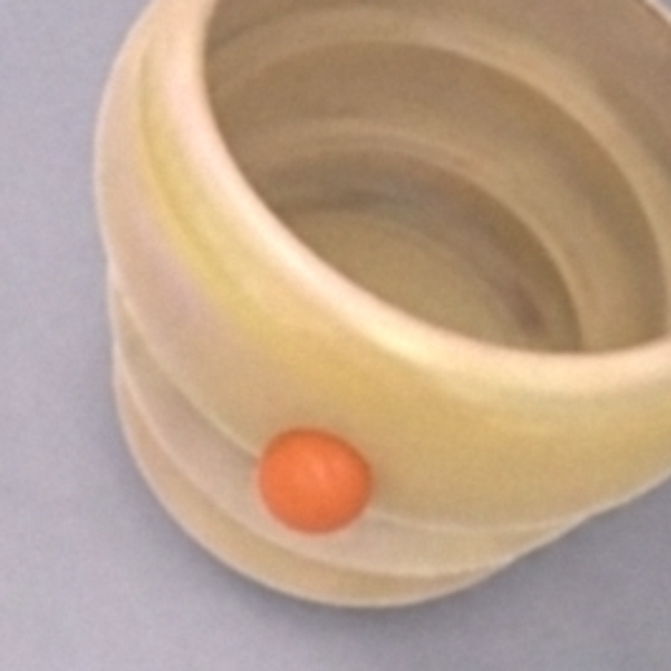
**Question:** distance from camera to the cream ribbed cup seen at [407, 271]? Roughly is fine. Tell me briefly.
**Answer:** That's 20 centimetres.

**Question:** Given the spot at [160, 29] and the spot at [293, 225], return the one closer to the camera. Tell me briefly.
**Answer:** Should be the spot at [160, 29].

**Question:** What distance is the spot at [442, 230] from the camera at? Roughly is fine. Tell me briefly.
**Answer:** Estimated at 20 centimetres.

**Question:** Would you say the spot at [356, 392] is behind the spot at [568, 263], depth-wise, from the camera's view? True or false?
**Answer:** false

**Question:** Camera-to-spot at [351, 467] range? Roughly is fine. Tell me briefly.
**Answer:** It's about 8 centimetres away.

